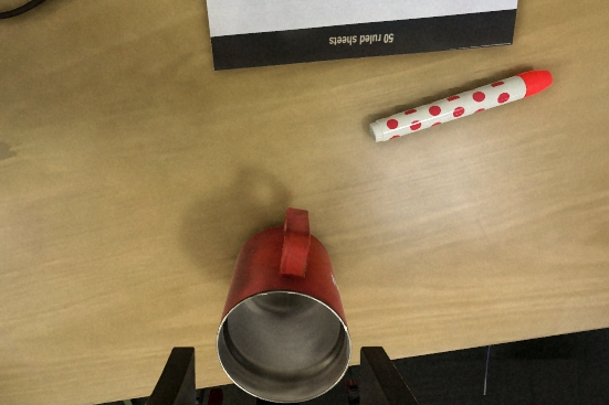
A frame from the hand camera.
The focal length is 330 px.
how far left or right do the fingers have to go to be in line with the white marker located at (415, 123)
I need it in millimetres. Positive means right. Answer: 106
how far ahead along the gripper direction is the red mug located at (275, 273)
I need it in millimetres. Answer: 97
how far forward along the gripper's pointing direction is the black cable located at (14, 12) relative to the finger tips
I need it in millimetres. Answer: 138
How far is the white marker located at (415, 123) in front of your fingers, counting only the direction they point? I need it in millimetres. Answer: 127
Does point (1, 19) lie closer than 680 millimetres to the tips of the claw? (Y/N) Answer: Y
